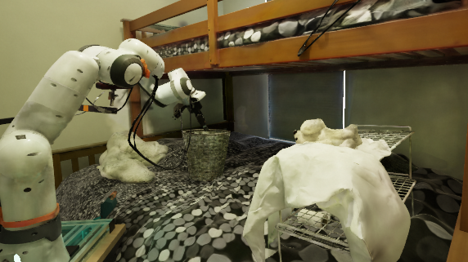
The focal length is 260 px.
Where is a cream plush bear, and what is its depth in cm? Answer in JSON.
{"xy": [345, 136], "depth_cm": 68.7}
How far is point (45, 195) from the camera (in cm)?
67.8
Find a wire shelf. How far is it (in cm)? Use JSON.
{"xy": [410, 150], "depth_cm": 95.2}
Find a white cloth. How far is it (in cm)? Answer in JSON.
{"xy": [382, 231], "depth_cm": 49.1}
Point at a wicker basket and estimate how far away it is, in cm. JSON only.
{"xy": [207, 174], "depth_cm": 144.5}
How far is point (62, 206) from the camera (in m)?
1.47
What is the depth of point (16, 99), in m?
1.61
